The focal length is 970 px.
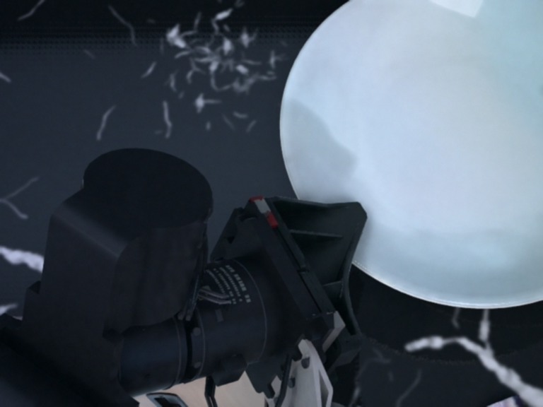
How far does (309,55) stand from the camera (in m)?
0.625

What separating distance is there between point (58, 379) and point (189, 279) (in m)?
0.076

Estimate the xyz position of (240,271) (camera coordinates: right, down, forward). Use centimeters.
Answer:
(-1.6, 3.5, 50.1)

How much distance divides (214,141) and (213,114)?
0.022 metres

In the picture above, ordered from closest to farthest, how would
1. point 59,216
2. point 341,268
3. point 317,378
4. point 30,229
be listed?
point 59,216 < point 317,378 < point 341,268 < point 30,229

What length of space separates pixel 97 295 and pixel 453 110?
31.6cm

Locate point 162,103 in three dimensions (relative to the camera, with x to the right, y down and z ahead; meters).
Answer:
(-0.080, -0.074, 0.715)

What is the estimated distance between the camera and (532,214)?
0.607 meters

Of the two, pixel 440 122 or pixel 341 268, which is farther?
pixel 440 122

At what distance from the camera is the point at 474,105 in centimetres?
63.7

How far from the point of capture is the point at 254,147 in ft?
2.273

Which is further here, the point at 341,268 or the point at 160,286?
the point at 341,268

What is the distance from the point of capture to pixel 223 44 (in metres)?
0.729

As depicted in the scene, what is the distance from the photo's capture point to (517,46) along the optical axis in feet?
2.130

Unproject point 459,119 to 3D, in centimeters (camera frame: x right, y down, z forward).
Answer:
(12.2, -5.5, 63.3)

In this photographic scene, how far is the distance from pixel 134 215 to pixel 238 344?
0.373 ft

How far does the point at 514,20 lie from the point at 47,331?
385 mm

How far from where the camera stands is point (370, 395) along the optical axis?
615 millimetres

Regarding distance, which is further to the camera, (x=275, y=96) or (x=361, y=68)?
(x=275, y=96)

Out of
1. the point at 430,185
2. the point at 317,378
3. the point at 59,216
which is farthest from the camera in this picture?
the point at 430,185

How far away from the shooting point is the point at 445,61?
649 mm

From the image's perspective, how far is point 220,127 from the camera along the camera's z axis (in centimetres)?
70.2
